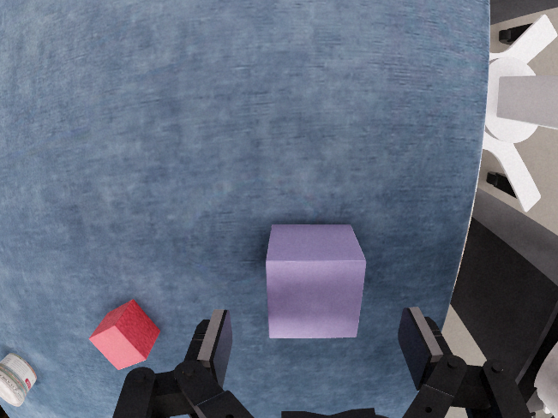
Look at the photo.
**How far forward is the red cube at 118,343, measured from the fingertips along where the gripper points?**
About 2.4 centimetres.

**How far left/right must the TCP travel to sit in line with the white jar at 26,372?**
31.8 centimetres to the left.

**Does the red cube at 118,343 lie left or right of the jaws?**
Left.

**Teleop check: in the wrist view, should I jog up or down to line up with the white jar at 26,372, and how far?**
15.0 centimetres down.

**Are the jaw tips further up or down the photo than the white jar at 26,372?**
Up.

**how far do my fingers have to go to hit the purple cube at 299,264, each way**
0.9 centimetres to the left; 2.6 centimetres up; 0.9 centimetres forward.

